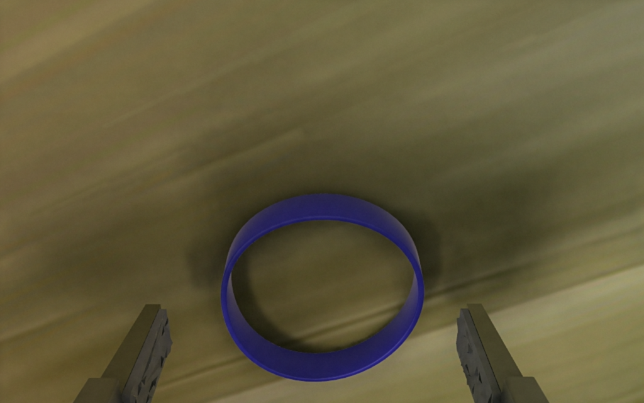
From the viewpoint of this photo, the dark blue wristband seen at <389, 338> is 20.8 cm away.
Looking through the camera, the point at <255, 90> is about 17.0 cm away.
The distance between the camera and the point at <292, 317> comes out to 21.4 cm.
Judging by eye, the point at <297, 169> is 18.3 cm from the camera.
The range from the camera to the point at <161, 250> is 19.9 cm.
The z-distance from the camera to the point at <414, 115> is 17.3 cm.
